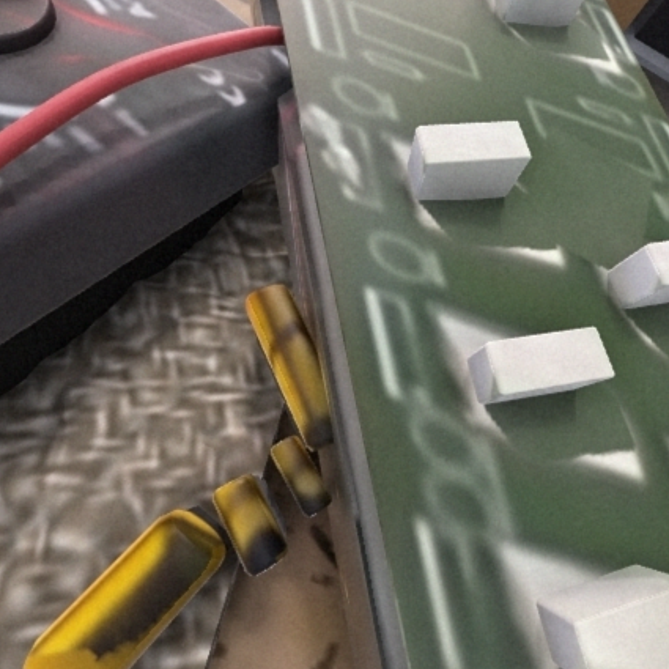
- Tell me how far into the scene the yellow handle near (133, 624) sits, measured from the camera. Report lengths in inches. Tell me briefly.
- I'd estimate 1.9in.
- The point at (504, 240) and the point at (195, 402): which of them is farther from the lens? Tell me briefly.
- The point at (195, 402), I'd say.
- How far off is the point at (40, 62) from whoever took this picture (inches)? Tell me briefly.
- 3.3in, roughly.
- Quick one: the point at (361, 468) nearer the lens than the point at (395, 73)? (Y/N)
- Y
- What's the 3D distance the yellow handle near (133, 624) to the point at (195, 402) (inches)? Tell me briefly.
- About 2.1in.
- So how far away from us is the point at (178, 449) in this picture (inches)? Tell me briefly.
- It's about 3.4in away.
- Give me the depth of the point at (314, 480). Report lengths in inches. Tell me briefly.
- I'd estimate 2.7in.
